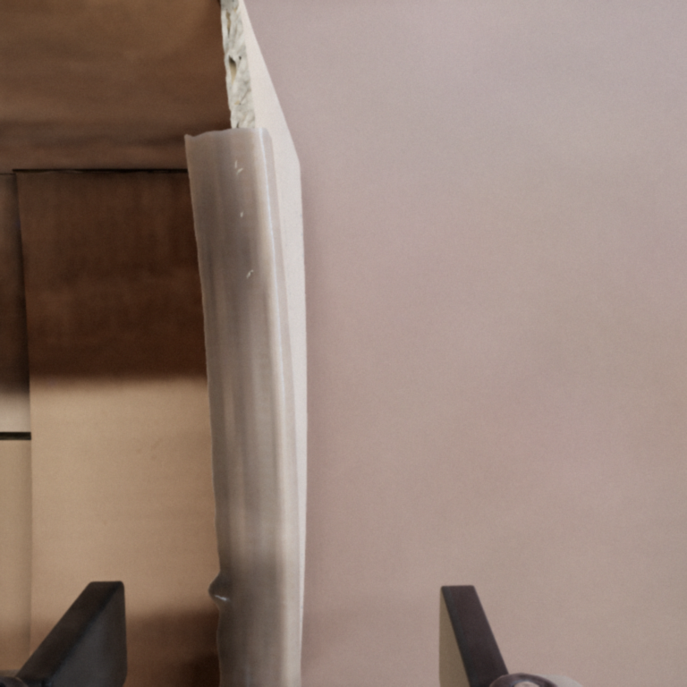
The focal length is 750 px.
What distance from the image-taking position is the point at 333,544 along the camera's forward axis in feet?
1.08

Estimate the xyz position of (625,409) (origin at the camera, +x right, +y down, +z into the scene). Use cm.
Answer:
(12.2, 2.9, 32.4)

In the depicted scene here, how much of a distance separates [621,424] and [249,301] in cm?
24.6

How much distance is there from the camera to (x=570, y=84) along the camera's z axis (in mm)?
311

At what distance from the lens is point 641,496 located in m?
0.33

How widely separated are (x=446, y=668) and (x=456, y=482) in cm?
19.0

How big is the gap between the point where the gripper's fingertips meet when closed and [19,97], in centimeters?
13.4

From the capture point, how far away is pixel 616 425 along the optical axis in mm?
325

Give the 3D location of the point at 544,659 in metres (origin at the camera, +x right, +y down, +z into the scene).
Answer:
(0.090, 0.142, 0.335)

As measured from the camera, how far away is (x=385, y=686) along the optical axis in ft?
1.10

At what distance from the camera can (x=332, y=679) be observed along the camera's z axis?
337mm

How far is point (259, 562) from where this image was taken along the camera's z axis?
0.13 m

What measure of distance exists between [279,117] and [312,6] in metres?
0.14

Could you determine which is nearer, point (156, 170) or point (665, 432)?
point (156, 170)

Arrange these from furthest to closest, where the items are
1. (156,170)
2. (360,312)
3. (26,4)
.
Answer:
(360,312) > (156,170) > (26,4)

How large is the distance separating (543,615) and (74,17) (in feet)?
1.00

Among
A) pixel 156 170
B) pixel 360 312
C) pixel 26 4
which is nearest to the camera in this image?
pixel 26 4

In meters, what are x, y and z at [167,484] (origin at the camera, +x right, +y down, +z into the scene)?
(-0.073, 0.059, 0.312)

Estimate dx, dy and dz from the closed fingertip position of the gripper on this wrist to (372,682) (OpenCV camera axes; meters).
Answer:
(0.025, 0.095, 0.178)

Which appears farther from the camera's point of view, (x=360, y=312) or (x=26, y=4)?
(x=360, y=312)

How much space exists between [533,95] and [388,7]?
0.230 feet

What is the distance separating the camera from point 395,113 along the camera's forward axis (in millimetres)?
313

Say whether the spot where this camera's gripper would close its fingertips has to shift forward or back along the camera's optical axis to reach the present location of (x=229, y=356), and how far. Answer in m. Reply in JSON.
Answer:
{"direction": "back", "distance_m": 0.032}

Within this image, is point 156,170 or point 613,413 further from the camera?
point 613,413

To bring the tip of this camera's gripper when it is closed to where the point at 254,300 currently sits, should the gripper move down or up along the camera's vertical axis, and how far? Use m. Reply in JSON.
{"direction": "up", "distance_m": 0.065}

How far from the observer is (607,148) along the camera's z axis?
1.026 ft

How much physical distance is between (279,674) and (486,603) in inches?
8.88
